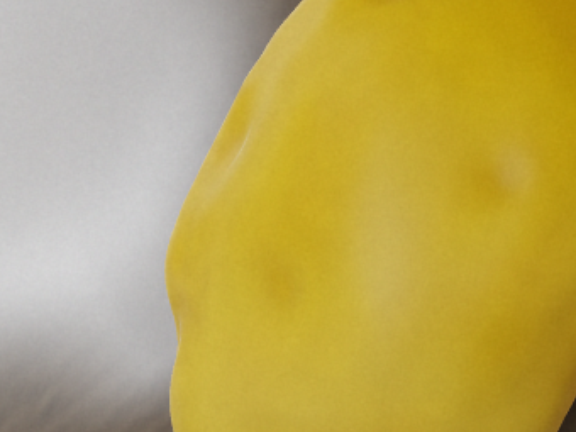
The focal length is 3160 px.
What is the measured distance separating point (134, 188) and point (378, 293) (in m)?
0.081

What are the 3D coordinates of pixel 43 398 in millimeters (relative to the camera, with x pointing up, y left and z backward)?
(-29, 39, -499)

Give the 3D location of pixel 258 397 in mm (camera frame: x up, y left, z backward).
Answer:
(-25, 4, -440)

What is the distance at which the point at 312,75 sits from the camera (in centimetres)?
44.4

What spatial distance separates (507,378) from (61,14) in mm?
108

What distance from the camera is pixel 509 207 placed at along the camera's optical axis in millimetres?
435

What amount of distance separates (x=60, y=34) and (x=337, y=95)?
0.078 meters

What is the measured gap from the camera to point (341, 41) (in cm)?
44.5

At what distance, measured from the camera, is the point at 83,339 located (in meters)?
0.501

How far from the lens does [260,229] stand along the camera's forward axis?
441mm

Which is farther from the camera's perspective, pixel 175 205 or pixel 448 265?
pixel 175 205

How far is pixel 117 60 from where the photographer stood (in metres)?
0.504

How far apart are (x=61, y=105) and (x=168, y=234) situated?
2.7 centimetres

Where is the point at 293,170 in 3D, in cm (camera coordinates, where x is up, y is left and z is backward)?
(0.6, -0.1, -43.9)

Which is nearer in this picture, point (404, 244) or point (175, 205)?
point (404, 244)

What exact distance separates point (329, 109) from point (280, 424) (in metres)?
0.044

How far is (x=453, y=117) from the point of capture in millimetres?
436

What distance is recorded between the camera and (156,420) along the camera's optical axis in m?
0.497

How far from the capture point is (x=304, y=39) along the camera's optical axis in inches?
17.74
